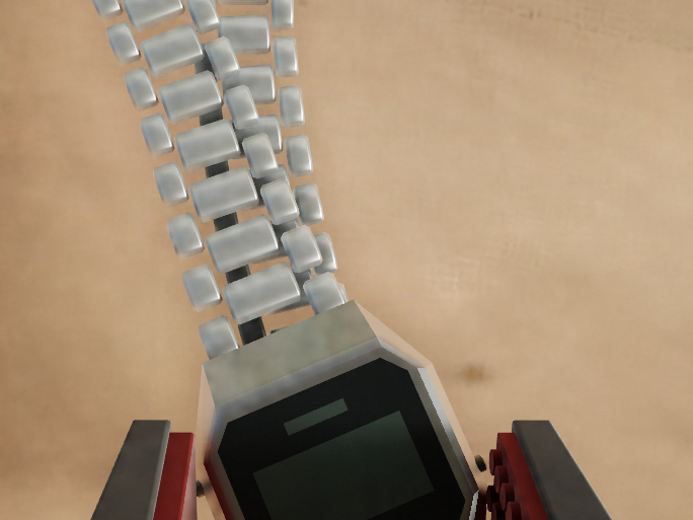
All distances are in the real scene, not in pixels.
The point at [525, 432] is how far from the point at [204, 143]? Tell me briefly. -> Close to 57 mm.
At what distance from the camera does the silver wristwatch at [359, 514] appear? Answer in a sentence. -> I'd estimate 138 mm.
What is the distance between the camera and the point at [525, 432]? Answer in a sentence. -> The camera is 138 mm from the point at [525, 432].
How far away from the viewer does the point at [206, 485] sit? Answer in a sentence. -> It's about 140 mm away.
distance camera the point at [367, 492]
Tell me briefly. -> Around 138 mm.
How far are the point at [458, 498] and the silver wristwatch at [359, 514] from each other? Tell me briefly. -> Roughly 12 mm.
